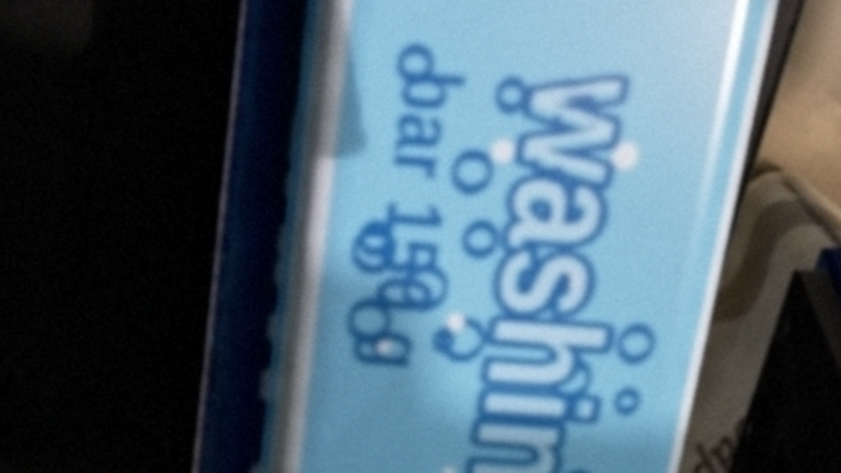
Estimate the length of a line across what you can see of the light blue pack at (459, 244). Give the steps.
Actual size ≈ 5.1 cm
Edge pixels: (284, 226), (719, 271)
Apparent size = √((719 − 284)² + (271 − 226)²) = 437 px
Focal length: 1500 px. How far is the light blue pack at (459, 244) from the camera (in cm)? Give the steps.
Depth = focal length × actual size ÷ apparent size = 1500 × 5.1 ÷ 437 = 17.5 cm
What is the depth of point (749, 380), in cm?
27.4
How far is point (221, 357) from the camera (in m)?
0.208
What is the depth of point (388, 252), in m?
0.174
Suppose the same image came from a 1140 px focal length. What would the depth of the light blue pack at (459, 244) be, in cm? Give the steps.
Depth = focal length × actual size ÷ apparent size = 1140 × 5.1 ÷ 437 = 13.3 cm
